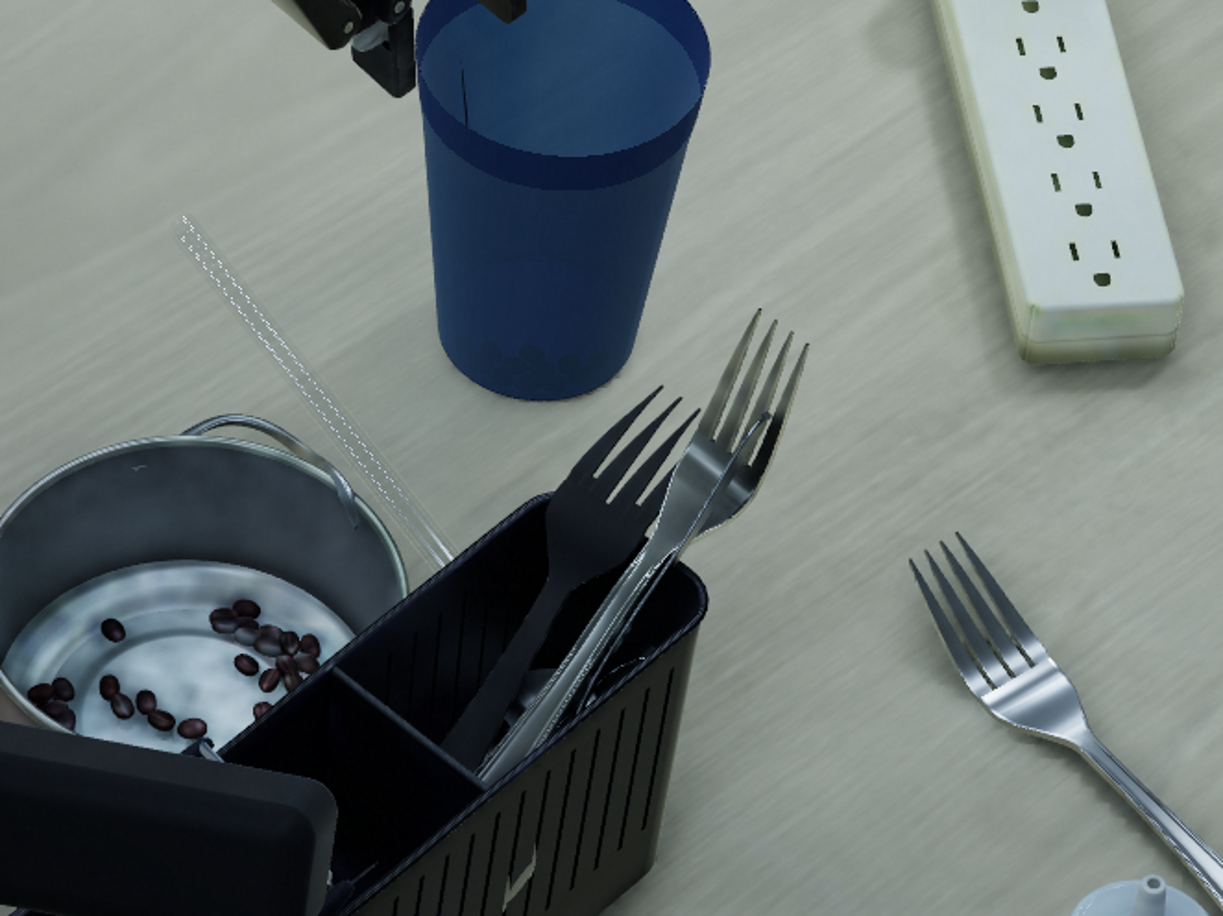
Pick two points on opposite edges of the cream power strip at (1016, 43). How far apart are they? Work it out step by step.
Actual size ≈ 5.3 cm
Opposite edges: (944, 61), (1110, 20)
Size in the image = √((1110 - 944)² + (61 - 20)²) = 171 px
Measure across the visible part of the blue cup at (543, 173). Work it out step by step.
Actual size ≈ 7.3 cm
Opposite edges: (427, 173), (679, 173)
Size in the image = 679 - 427 = 252 px
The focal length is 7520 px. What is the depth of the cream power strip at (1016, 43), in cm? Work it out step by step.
Depth = focal length · actual size / size in the image = 7520 · 5.3 / 171 = 233.1 cm
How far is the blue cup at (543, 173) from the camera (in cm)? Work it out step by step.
Depth = focal length · actual size / size in the image = 7520 · 7.3 / 252 = 217.8 cm
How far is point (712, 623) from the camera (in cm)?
215.5
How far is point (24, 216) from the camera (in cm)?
224.0
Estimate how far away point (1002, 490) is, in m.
2.20
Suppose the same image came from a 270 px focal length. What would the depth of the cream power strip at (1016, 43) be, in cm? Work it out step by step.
Depth = focal length · actual size / size in the image = 270 · 5.3 / 171 = 8.4 cm
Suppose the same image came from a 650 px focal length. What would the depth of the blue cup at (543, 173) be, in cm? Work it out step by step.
Depth = focal length · actual size / size in the image = 650 · 7.3 / 252 = 18.8 cm
